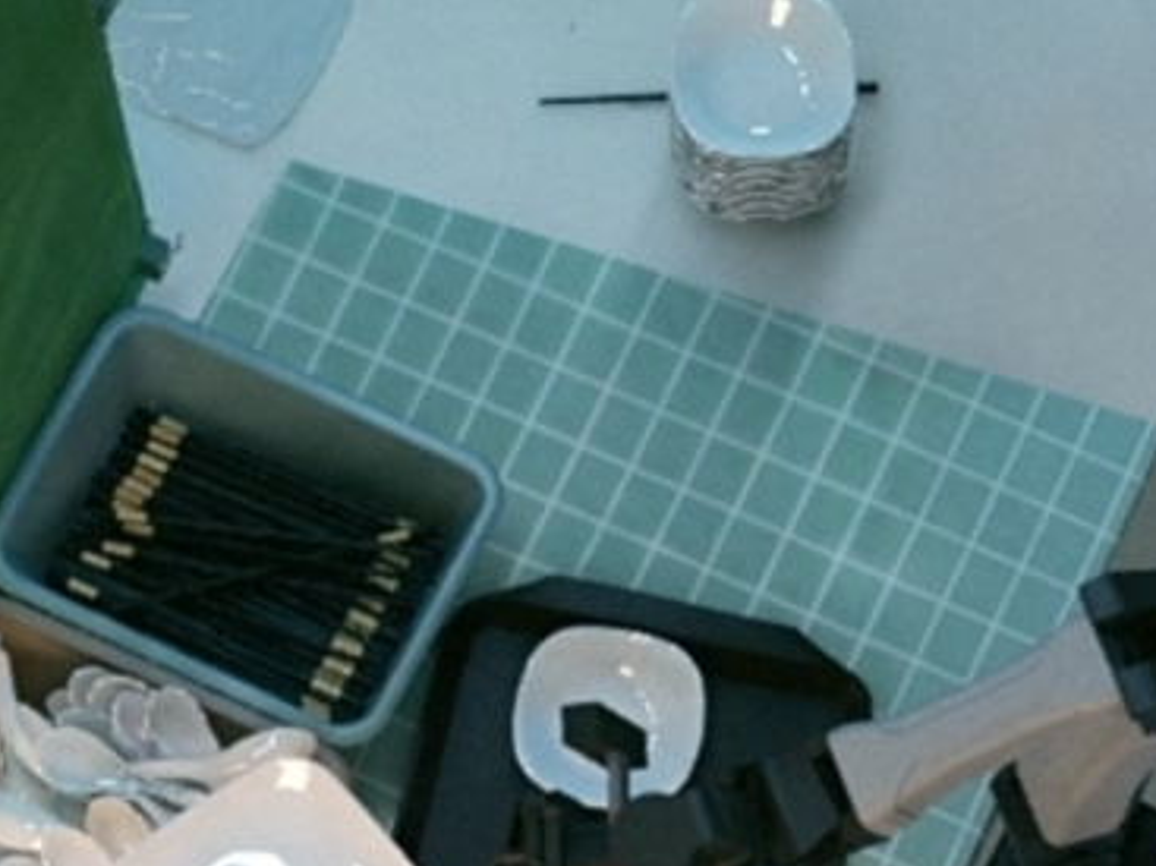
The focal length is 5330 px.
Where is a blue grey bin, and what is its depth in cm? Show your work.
Pixel: (322, 433)
Edge pixels: (41, 428), (443, 619)
Apparent size = sqrt((443 - 41)^2 + (619 - 428)^2) = 445 px
Physical size ≈ 30.3 cm
Distance = focal length * physical size / apparent size = 5330 * 30.3 / 445 = 362.9 cm
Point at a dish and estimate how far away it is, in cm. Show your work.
Pixel: (779, 83)
Edge pixels: (668, 78), (852, 78)
Apparent size = 852 - 668 = 184 px
Physical size ≈ 12.7 cm
Distance = focal length * physical size / apparent size = 5330 * 12.7 / 184 = 367.9 cm
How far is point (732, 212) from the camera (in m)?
3.727
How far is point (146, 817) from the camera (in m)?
3.538
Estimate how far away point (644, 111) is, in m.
3.785
